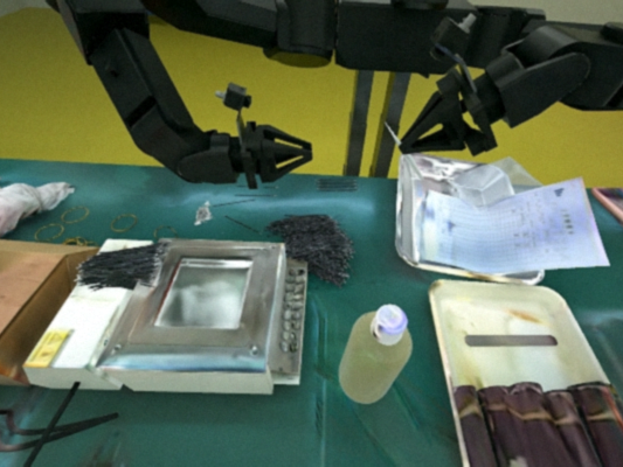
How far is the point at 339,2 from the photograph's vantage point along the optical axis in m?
0.55

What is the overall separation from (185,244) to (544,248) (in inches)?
23.21

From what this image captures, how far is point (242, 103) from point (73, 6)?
21.9cm

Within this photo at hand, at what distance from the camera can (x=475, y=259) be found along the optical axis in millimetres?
552

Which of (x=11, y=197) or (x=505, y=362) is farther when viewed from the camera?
(x=11, y=197)

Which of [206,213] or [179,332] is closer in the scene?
[179,332]

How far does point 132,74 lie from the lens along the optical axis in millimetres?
418

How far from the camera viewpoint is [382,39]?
0.58m

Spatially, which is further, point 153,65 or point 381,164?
point 381,164

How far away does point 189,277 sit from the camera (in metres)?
0.41

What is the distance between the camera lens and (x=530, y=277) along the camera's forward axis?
48.4cm

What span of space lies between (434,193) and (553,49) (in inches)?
16.15

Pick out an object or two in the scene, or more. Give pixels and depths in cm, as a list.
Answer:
- crumpled cloth [42, 200]: 63.4 cm
- paper sheet [539, 235]: 52.3 cm
- shiny tray [430, 166]: 71.9 cm

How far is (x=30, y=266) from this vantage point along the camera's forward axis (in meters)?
0.44

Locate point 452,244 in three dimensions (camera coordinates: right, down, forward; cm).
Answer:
(28.2, 2.2, 57.9)

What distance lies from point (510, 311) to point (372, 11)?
1.929 ft

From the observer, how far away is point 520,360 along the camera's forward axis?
0.43m

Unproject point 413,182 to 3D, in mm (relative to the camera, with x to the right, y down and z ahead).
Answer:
(249, -123, 715)
